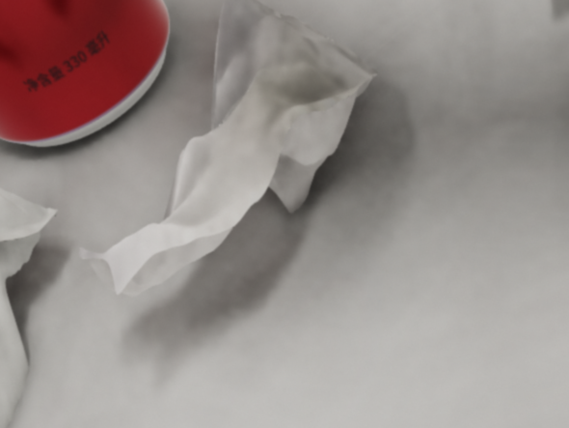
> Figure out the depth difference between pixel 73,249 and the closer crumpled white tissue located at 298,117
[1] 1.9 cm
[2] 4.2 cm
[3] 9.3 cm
2
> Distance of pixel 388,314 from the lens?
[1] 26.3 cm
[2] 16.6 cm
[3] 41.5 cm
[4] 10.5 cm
1
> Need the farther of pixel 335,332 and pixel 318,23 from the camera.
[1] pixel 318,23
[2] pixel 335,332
1
